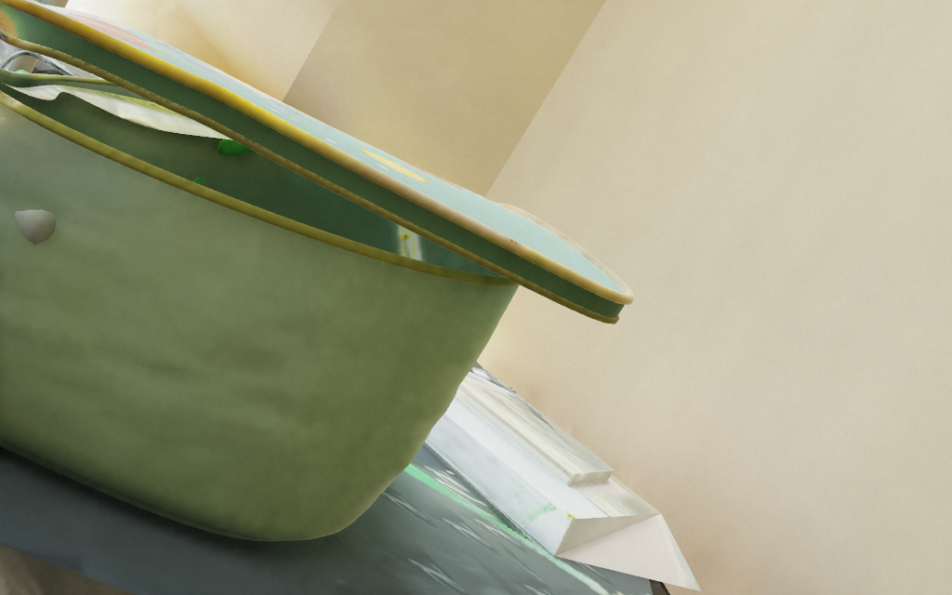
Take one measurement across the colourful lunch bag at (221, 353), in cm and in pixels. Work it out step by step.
Physical size ~ 14.2 cm
Endpoints: (148, 511), (328, 125)
Size in the image = sqrt((328 - 148)**2 + (511 - 125)**2) = 426 px
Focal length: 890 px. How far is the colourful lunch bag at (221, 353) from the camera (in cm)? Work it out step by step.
Depth = focal length * physical size / size in the image = 890 * 14.2 / 426 = 29.7 cm
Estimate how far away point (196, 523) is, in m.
0.311
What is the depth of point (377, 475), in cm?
32.8
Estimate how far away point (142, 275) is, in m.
0.274
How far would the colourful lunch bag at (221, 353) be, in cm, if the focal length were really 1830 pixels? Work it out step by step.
Depth = focal length * physical size / size in the image = 1830 * 14.2 / 426 = 61.0 cm
